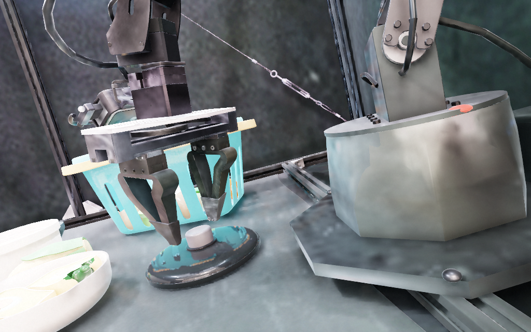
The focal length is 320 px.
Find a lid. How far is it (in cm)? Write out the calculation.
Pixel: (232, 246)
Edge pixels: (145, 273), (258, 235)
Size in the image = sqrt((258 - 145)**2 + (273 - 235)**2) = 119 px
Real size ~ 11.1 cm
Distance = focal length * real size / size in the image = 320 * 11.1 / 119 = 29.8 cm
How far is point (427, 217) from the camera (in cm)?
18.8
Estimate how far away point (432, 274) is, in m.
0.158
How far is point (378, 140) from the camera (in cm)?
19.4
